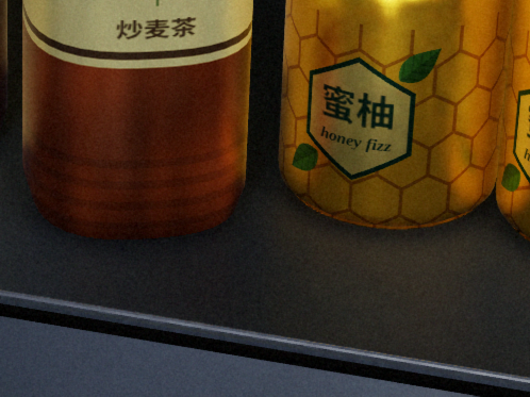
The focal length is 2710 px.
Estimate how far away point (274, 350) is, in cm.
72.8
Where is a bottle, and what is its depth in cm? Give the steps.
Location: (127, 94)
Endpoints: (22, 62), (250, 62)
Span in pixels = 250 - 22 = 228 px
Real span ≈ 6.4 cm
Distance from the camera = focal length · real span / span in pixels = 2710 · 6.4 / 228 = 76.1 cm
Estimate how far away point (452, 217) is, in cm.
79.2
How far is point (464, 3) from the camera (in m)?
0.754
